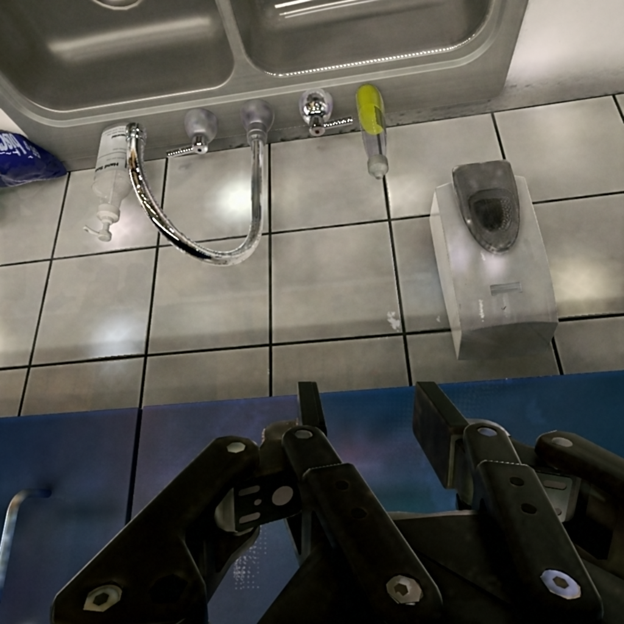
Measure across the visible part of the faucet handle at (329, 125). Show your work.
Real size ~ 5.9 cm
Edges: (308, 126), (345, 125)
Size in pixels = sqrt((345 - 308)**2 + (126 - 125)**2) = 37 px
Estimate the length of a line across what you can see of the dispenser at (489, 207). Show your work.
Real size ~ 7.9 cm
Edges: (459, 213), (519, 203)
Size in pixels = sqrt((519 - 459)**2 + (213 - 203)**2) = 61 px
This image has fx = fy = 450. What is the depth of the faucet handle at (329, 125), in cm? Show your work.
Distance from the camera = focal length * real size / size in pixels = 450 * 5.9 / 37 = 71.8 cm
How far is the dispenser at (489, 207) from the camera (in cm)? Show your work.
Distance from the camera = focal length * real size / size in pixels = 450 * 7.9 / 61 = 58.3 cm
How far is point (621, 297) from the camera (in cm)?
64.5
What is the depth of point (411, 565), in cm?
7.5
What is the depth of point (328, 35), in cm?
73.8
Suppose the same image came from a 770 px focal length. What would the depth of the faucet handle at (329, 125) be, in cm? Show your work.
Distance from the camera = focal length * real size / size in pixels = 770 * 5.9 / 37 = 122.8 cm
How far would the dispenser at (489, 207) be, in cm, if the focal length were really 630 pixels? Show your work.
Distance from the camera = focal length * real size / size in pixels = 630 * 7.9 / 61 = 81.6 cm
